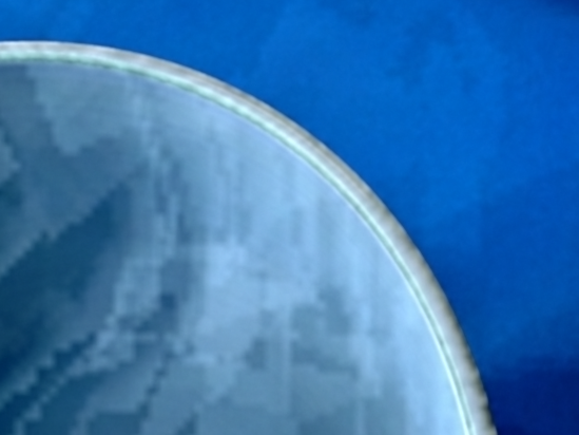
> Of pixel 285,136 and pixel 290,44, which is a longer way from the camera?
Pixel 290,44.
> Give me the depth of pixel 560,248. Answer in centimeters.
22.6 cm.
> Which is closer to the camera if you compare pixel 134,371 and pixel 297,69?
Pixel 134,371.
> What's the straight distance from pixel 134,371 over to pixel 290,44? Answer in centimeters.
7.8 cm.
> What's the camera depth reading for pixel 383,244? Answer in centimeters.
15.3 cm.
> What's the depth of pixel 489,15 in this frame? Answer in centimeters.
25.0 cm.
